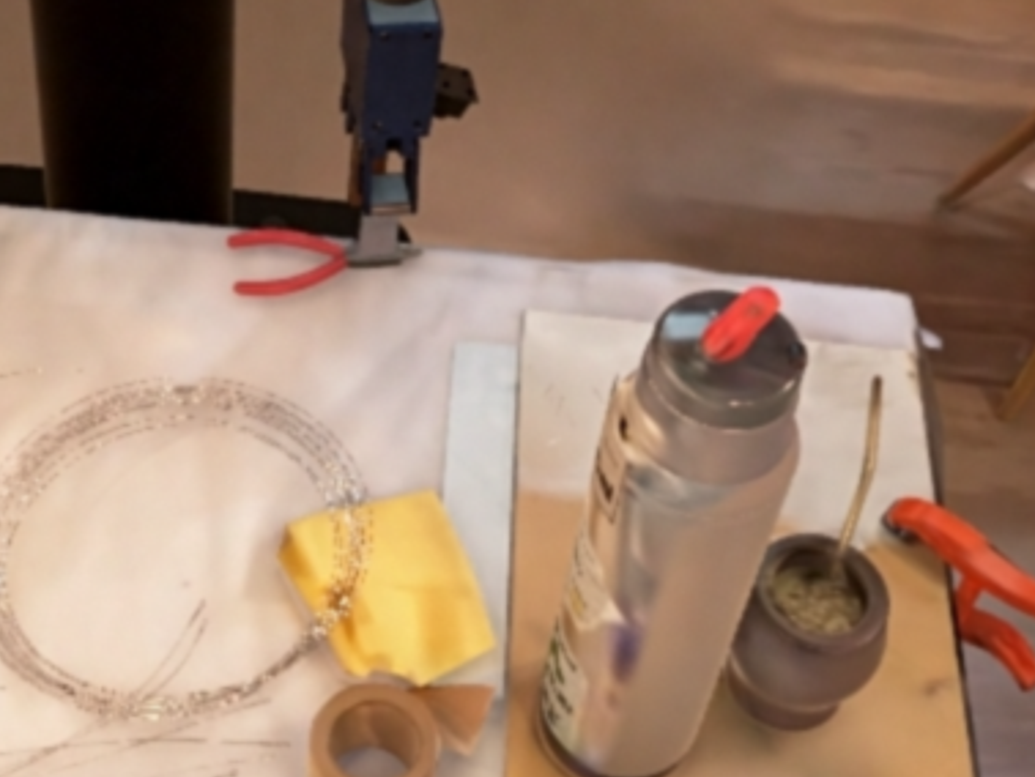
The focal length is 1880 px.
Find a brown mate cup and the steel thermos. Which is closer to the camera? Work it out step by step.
Brown mate cup: pixel (814, 655), depth ≈ 91.7 cm
Steel thermos: pixel (663, 627), depth ≈ 82.8 cm
Compare the depths: 82.8 < 91.7
Closer to the camera: steel thermos
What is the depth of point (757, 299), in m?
0.72
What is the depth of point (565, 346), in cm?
114.3
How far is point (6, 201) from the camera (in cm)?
189.0
